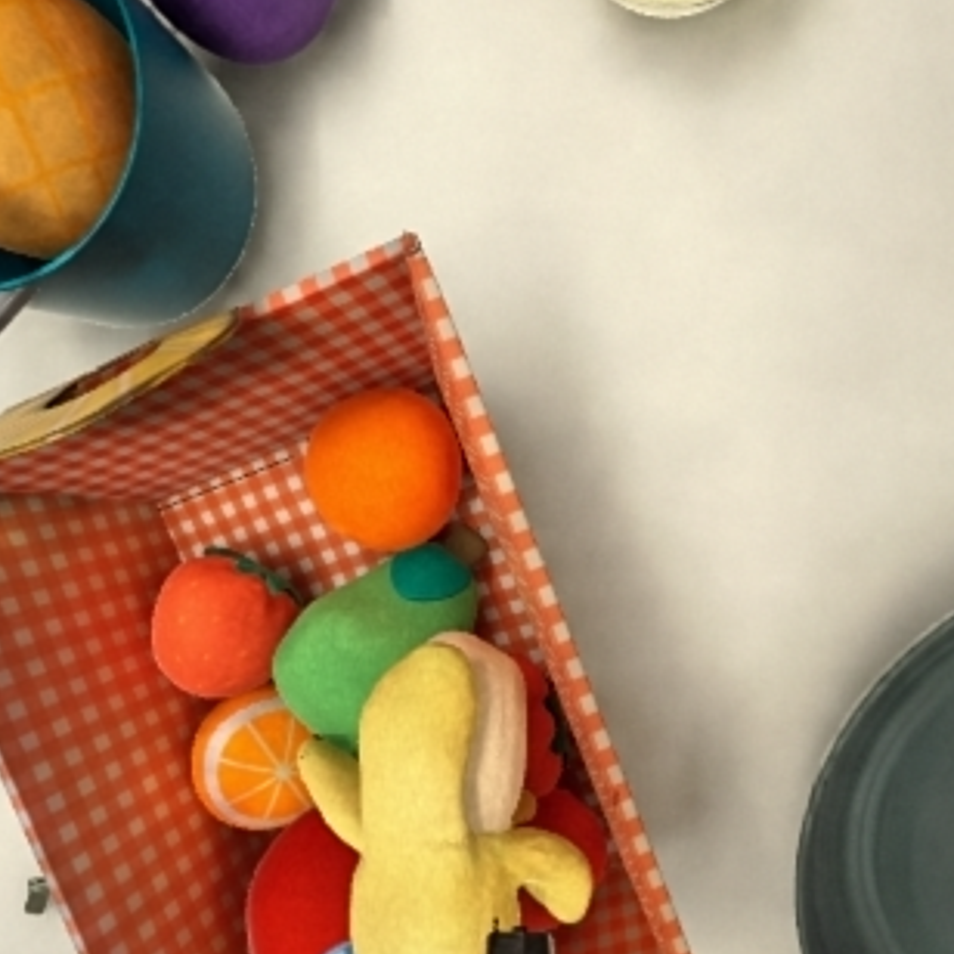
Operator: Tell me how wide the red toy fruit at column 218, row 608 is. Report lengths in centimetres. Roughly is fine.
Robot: 5
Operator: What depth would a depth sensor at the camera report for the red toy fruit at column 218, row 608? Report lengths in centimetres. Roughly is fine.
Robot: 25
